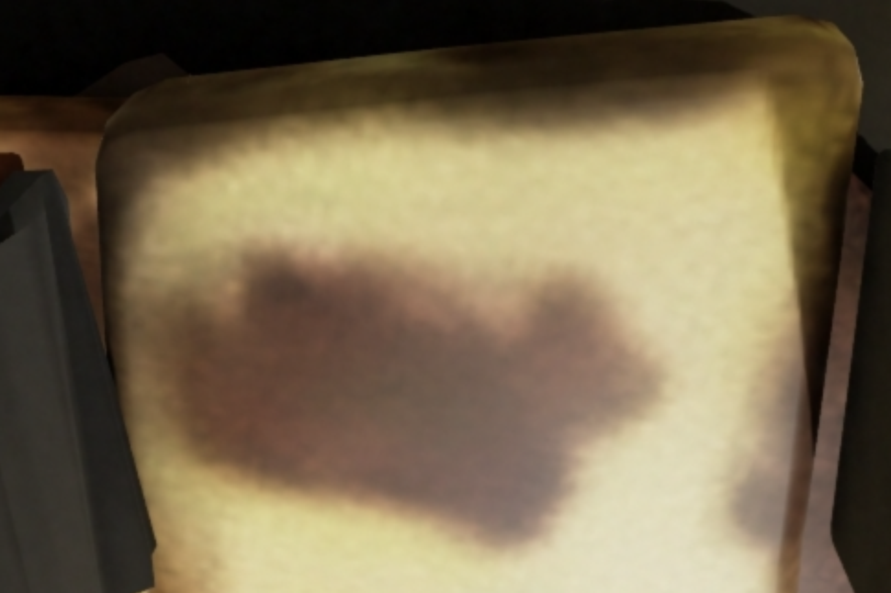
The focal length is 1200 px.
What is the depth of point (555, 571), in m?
0.074
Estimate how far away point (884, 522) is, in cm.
6.2
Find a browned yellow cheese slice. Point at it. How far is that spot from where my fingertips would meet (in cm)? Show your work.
Where the fingertips would meet: pixel (478, 364), depth ≈ 6.8 cm
Browned yellow cheese slice: pixel (541, 513), depth ≈ 7.2 cm
Ahead = object depth − fingertip depth = 7.2 − 6.8 = 0.4 cm
Right of the fingertips ≈ 0.4 cm
Down from the fingertips ≈ 0.9 cm
Distance = √(ahead² + right² + down²) = √(0.4² + 0.4² + 0.9²) = 1.1 cm
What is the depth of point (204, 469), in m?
0.070
